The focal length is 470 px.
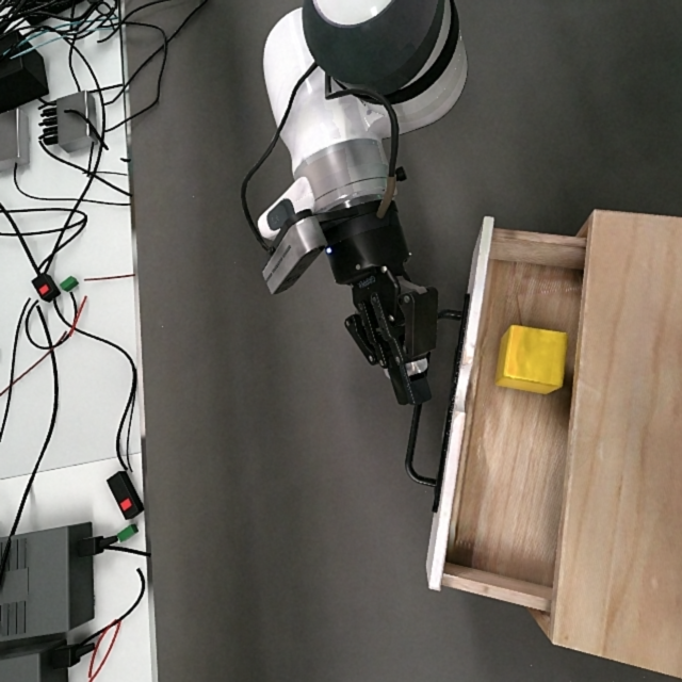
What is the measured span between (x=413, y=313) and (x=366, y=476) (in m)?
0.276

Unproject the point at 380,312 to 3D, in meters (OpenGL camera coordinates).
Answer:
(0.036, 0.025, -0.423)

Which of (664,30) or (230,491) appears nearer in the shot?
(230,491)

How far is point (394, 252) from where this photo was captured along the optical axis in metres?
0.413

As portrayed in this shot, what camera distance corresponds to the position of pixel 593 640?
1.104 feet

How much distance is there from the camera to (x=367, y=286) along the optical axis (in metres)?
0.442

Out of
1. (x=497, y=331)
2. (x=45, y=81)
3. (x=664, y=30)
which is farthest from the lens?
(x=45, y=81)

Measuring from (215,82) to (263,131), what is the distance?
134 mm

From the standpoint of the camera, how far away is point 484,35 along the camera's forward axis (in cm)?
71.3

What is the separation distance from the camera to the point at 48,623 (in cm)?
55.9

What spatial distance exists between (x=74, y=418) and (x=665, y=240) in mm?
733

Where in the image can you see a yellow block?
(545,361)

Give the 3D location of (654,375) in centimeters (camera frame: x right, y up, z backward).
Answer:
(24.7, -2.7, -37.3)

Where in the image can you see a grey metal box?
(57, 589)

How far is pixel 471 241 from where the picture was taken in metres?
0.637

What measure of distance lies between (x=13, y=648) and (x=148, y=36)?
0.949 metres

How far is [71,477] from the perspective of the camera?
0.651 meters

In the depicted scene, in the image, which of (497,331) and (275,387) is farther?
(275,387)

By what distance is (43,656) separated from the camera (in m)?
0.557

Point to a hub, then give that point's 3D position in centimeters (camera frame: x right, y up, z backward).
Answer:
[72, 126], at (-43.7, 35.0, -77.2)
